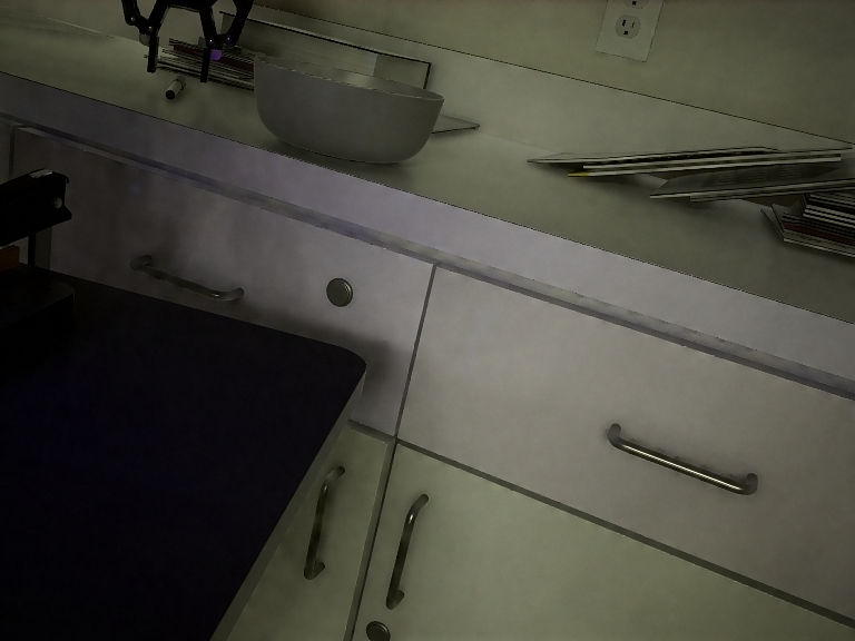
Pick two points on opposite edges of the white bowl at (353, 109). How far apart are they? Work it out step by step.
Physical size: about 15.2 cm
Opposite edges: (255, 97), (431, 132)
Apparent size = sqrt((431 - 255)^2 + (132 - 97)^2) = 179 px
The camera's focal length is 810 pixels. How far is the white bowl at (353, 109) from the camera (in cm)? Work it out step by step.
Distance from the camera = focal length * physical size / apparent size = 810 * 15.2 / 179 = 68.8 cm
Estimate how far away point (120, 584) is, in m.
0.236
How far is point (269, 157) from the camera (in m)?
0.674
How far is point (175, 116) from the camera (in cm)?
73.3
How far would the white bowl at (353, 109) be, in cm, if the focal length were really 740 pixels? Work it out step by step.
Distance from the camera = focal length * physical size / apparent size = 740 * 15.2 / 179 = 62.8 cm
